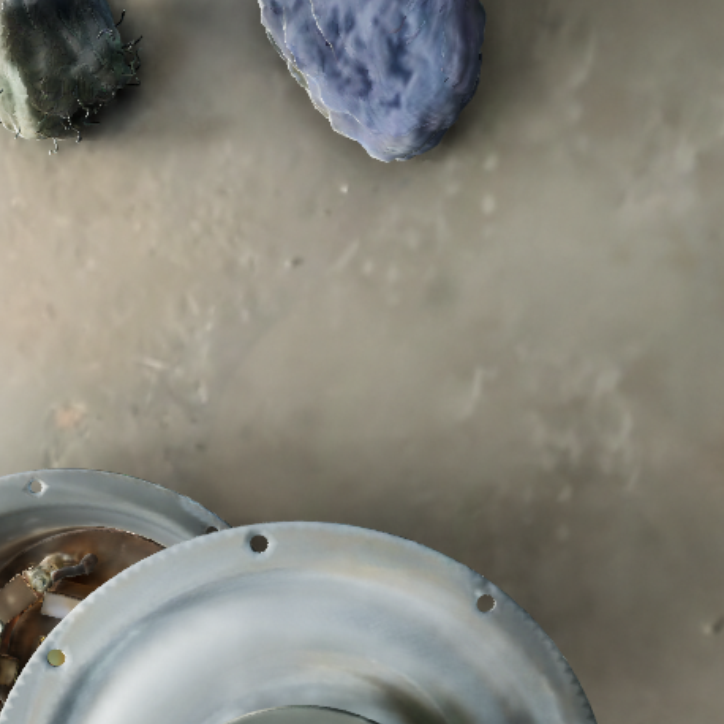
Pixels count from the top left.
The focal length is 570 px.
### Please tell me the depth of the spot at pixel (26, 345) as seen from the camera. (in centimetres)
17.1 cm.

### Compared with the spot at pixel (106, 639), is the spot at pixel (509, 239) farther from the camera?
Yes.

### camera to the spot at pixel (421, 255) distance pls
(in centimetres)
19.5 cm.

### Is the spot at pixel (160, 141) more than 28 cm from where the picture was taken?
No.

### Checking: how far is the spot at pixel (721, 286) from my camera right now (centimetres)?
21.4 cm.

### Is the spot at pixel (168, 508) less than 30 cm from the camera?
Yes.

